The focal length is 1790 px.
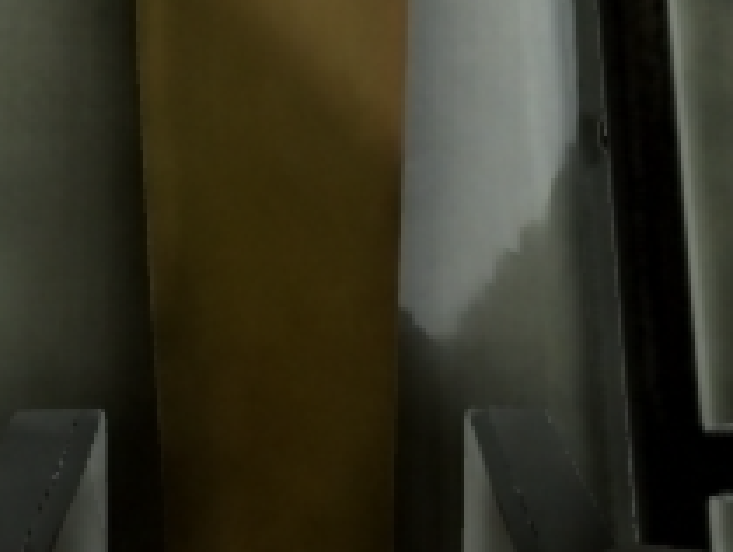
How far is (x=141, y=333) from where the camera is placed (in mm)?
157

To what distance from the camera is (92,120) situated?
15.8 centimetres

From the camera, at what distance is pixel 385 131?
150mm

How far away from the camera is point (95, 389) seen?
0.156m

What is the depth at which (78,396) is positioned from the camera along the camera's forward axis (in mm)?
156

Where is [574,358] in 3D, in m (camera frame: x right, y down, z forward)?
(0.019, 0.007, 0.164)

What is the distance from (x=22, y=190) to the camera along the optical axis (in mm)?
157

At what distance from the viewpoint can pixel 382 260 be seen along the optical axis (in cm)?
14.9

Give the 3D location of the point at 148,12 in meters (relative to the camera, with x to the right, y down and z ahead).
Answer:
(-0.018, -0.022, 0.148)

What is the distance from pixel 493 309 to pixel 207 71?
0.035 metres

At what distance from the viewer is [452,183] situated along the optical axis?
0.162 m

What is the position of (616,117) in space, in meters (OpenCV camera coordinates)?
(0.023, -0.015, 0.165)

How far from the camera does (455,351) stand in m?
0.161
